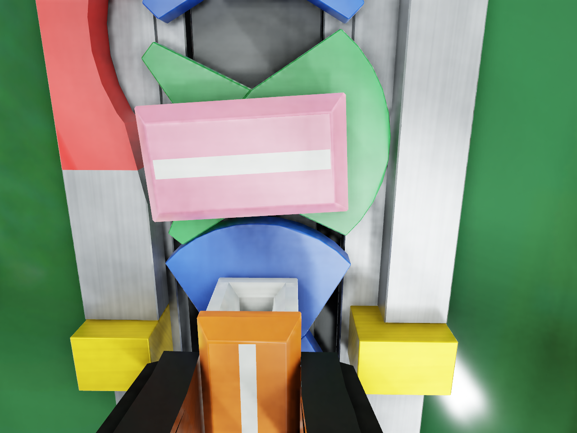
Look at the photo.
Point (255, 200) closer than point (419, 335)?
Yes.
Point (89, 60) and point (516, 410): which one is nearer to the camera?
point (89, 60)
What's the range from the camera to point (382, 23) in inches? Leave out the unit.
3.4
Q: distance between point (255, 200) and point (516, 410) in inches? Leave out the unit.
4.7
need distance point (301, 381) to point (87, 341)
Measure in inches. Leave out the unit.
2.0
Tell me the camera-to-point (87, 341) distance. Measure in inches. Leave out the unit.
3.5
